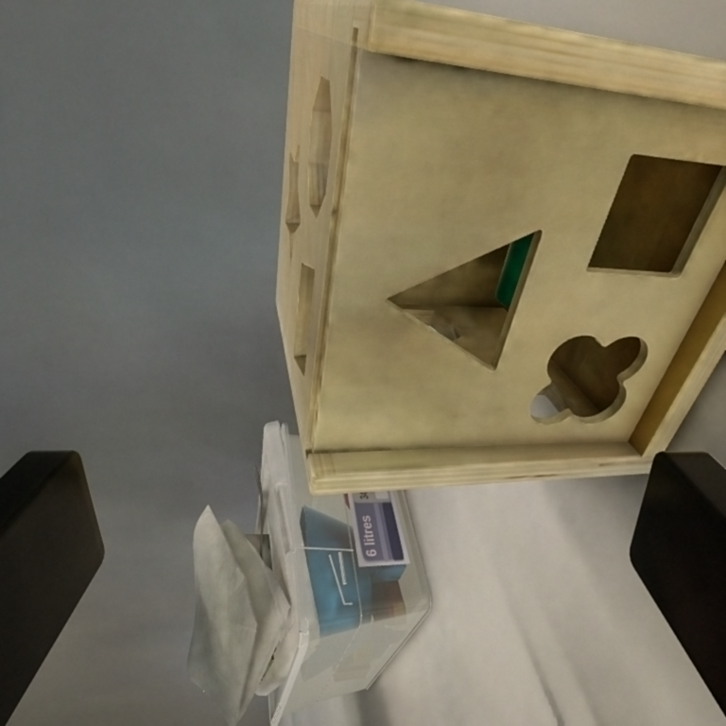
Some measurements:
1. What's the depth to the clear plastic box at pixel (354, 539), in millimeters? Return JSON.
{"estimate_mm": 454}
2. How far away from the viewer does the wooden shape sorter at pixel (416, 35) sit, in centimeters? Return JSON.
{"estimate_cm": 10.8}
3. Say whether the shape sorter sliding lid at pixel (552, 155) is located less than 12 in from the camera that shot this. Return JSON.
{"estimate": true}
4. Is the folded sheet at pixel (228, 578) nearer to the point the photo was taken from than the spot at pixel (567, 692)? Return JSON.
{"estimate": false}
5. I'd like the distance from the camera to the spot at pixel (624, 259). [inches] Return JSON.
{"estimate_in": 8.5}
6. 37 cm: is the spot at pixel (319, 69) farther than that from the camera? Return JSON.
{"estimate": false}
